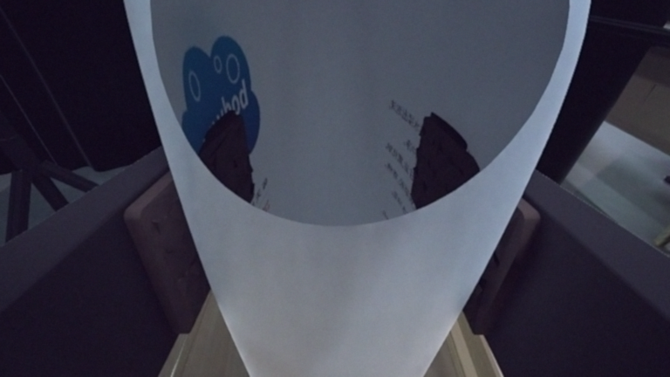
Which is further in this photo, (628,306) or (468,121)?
(468,121)

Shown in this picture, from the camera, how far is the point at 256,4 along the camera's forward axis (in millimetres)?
79

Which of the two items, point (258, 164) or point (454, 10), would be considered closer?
point (454, 10)

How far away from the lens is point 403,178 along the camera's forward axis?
0.10 metres

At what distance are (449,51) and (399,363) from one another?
0.06 meters

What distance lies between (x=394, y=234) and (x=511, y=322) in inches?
1.34

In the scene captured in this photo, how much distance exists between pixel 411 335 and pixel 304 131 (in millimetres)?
95

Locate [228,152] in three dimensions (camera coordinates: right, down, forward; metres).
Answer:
(-0.024, -0.008, 0.062)

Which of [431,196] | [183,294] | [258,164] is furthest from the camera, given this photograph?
[258,164]

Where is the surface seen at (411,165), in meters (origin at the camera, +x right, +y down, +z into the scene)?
(0.025, -0.007, 0.091)

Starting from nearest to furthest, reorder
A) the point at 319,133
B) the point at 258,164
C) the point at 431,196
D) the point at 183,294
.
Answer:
the point at 183,294 < the point at 431,196 < the point at 258,164 < the point at 319,133

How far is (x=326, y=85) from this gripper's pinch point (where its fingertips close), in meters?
0.04

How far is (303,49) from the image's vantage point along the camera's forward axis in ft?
0.33

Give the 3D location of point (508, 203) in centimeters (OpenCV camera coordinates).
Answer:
(1.3, 0.1, 2.0)

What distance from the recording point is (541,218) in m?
0.04

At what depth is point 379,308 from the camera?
0.089 feet

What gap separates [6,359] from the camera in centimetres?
2.2

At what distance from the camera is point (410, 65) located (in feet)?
0.27

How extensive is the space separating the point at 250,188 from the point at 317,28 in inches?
2.41

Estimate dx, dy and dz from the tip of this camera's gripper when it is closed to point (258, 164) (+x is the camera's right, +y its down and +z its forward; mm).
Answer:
(-26, 0, 18)

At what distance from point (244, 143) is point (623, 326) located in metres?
0.07

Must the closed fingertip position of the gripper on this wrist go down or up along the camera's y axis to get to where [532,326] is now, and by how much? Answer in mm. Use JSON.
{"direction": "down", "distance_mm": 26}

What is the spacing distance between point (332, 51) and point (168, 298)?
3.65 inches

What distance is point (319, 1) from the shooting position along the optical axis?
94 millimetres

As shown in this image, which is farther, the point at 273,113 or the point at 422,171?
the point at 273,113

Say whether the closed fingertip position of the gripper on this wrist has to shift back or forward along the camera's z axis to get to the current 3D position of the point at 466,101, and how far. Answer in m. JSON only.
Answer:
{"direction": "back", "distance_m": 0.023}

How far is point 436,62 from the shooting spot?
69 mm
